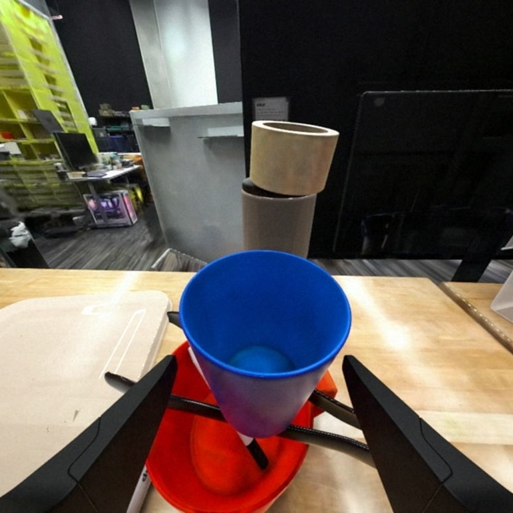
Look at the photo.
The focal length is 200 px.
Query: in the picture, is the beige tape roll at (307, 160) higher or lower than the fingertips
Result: Higher.
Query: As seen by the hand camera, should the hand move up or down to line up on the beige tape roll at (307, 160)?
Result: up
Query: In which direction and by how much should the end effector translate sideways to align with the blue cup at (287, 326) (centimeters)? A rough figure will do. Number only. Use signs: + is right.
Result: +2
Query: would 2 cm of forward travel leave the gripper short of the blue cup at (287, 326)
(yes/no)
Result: Yes.
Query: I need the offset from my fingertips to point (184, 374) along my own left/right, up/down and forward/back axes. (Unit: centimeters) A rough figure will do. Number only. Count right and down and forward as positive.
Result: (-8, +11, +8)
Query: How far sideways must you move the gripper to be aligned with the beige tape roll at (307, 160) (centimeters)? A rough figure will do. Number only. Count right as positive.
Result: +3
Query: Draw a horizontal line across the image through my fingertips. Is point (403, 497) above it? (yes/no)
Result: No.
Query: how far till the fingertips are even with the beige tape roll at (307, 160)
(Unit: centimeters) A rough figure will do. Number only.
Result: 7
